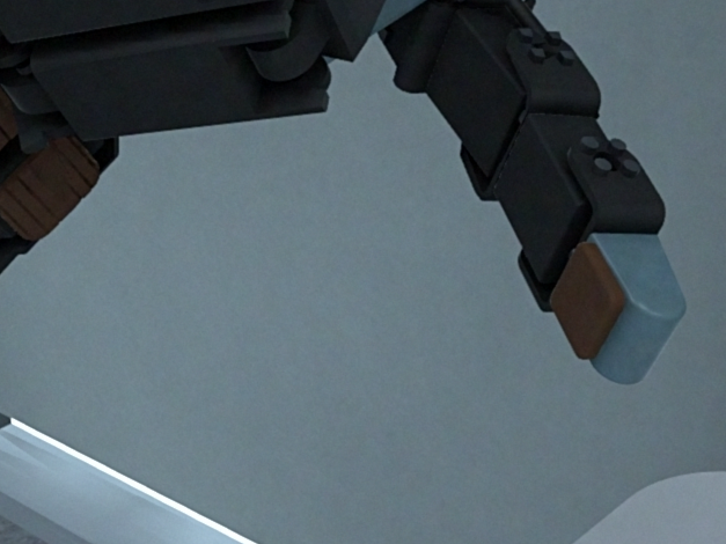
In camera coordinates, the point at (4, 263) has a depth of 32 cm.
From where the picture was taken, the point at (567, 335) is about 29 cm away.
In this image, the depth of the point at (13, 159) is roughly 31 cm.
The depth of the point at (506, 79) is 32 cm.
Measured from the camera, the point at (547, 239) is 30 cm away.
